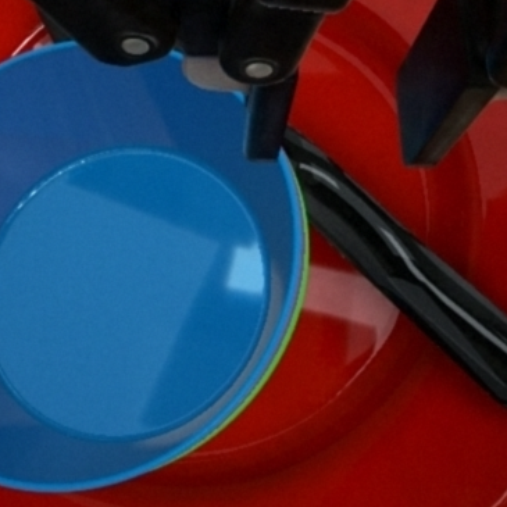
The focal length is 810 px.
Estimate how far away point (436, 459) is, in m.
0.213
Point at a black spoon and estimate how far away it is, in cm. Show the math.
Position in the image: (327, 192)
Edges: (381, 292), (424, 244)
Span in pixels = √((424 − 381)² + (292 − 244)²) = 64 px
True span ≈ 1.8 cm
Depth = focal length × true span ÷ span in pixels = 810 × 1.8 ÷ 64 = 22.8 cm
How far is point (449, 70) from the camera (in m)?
0.138
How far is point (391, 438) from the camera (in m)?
0.221
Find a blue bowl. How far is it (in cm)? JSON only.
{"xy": [35, 306], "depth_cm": 25.2}
